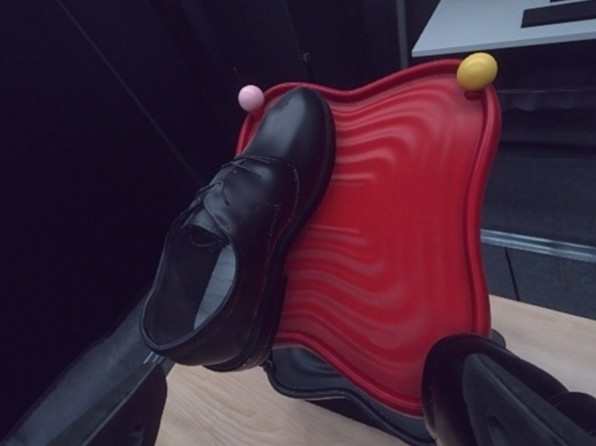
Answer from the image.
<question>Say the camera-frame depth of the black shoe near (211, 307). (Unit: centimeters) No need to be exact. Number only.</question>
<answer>28</answer>
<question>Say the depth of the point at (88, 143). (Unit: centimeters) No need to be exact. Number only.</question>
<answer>135</answer>
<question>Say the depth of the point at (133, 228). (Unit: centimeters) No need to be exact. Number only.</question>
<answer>164</answer>
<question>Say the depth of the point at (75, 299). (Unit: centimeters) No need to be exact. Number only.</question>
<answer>150</answer>
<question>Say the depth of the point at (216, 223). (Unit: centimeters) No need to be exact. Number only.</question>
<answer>21</answer>
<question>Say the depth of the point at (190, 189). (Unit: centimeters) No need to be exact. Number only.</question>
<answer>170</answer>
